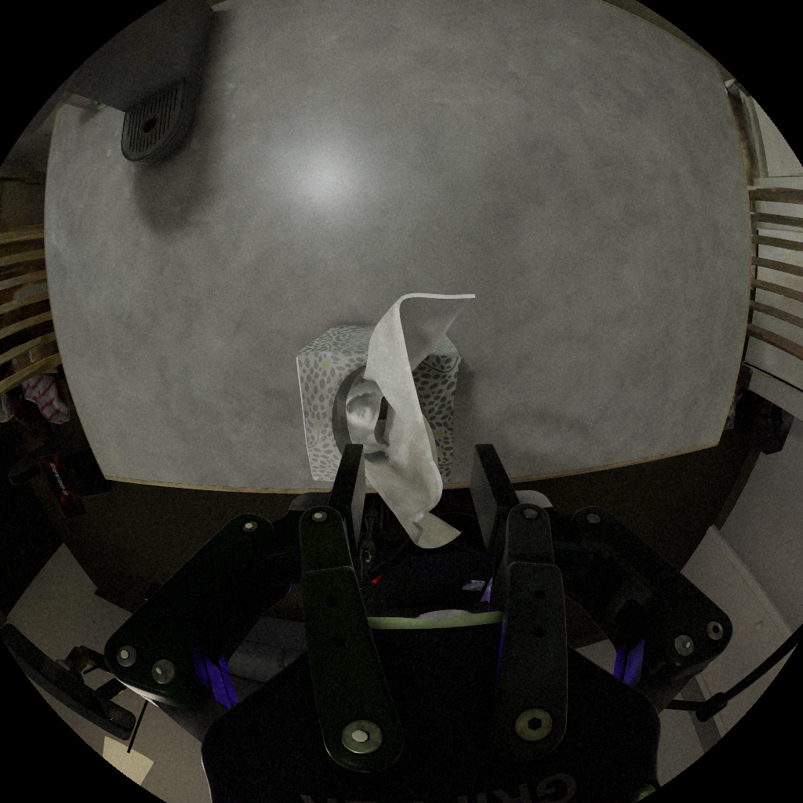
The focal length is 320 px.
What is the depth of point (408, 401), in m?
0.110
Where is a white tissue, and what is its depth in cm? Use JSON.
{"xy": [403, 353], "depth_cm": 10.7}
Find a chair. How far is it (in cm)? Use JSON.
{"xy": [48, 363], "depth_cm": 47.5}
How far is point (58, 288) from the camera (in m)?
0.285
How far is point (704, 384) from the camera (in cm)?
35.4
